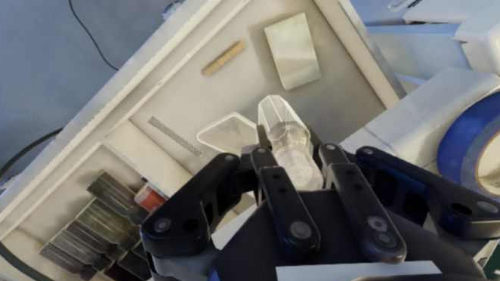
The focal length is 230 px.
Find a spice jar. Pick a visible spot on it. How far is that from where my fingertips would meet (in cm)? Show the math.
Where the fingertips would meet: pixel (282, 135), depth ≈ 17.2 cm
Spice jar: pixel (118, 203), depth ≈ 39.9 cm
Ahead = object depth - fingertip depth = 39.9 - 17.2 = 22.7 cm
Right of the fingertips ≈ -25.6 cm
Down from the fingertips ≈ 13.5 cm
Distance = √(ahead² + right² + down²) = √(22.7² + (-25.6)² + 13.5²) = 36.8 cm
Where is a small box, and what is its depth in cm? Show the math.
Position in the image: (296, 52)
Edges: (284, 20), (304, 83)
Span in pixels = √((304 - 284)² + (83 - 20)²) = 66 px
Physical span ≈ 9.4 cm
Distance from the camera = focal length · physical span / span in pixels = 230 · 9.4 / 66 = 32.8 cm
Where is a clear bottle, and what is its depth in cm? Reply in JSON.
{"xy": [277, 131], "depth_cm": 14.0}
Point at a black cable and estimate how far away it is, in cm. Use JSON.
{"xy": [31, 272], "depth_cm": 26.1}
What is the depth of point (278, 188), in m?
0.089
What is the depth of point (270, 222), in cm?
8.2
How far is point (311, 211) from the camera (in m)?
0.087
